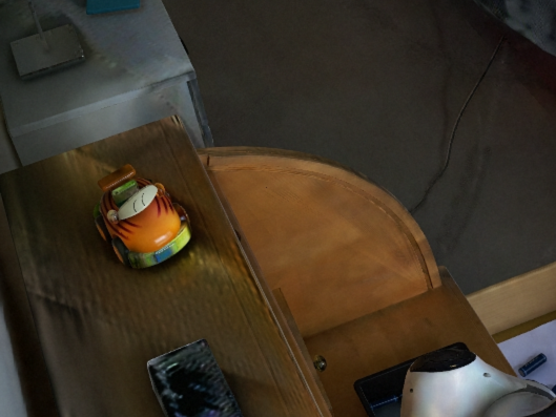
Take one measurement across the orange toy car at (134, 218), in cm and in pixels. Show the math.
Real size ≈ 8.7 cm
Edges: (106, 240), (168, 193)
Size in the image = √((168 - 106)² + (240 - 193)²) = 78 px
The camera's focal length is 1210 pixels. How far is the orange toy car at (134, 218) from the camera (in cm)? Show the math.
Depth = focal length × real size / size in the image = 1210 × 8.7 / 78 = 135.0 cm
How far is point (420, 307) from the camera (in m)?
1.793
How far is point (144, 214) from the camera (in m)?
1.314
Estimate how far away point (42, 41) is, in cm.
254.4
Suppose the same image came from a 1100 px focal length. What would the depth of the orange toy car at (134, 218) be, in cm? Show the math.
Depth = focal length × real size / size in the image = 1100 × 8.7 / 78 = 122.7 cm
